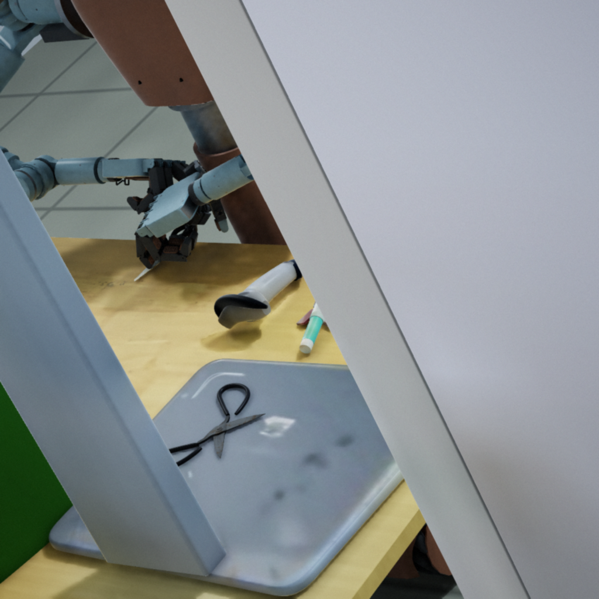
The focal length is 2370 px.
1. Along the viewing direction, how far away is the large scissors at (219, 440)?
From where the picture was taken, the large scissors at (219, 440) is about 3.49 metres away.
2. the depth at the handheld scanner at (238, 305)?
The handheld scanner at (238, 305) has a depth from the camera of 3.73 metres.
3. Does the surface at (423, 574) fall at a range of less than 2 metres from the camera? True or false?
false
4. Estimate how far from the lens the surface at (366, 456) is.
The surface at (366, 456) is at a depth of 3.30 metres.
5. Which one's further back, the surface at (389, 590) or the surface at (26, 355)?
Measured from the camera, the farther of the surface at (389, 590) and the surface at (26, 355) is the surface at (389, 590).
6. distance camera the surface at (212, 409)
Relative to the camera, the surface at (212, 409) sits at a depth of 3.58 metres.
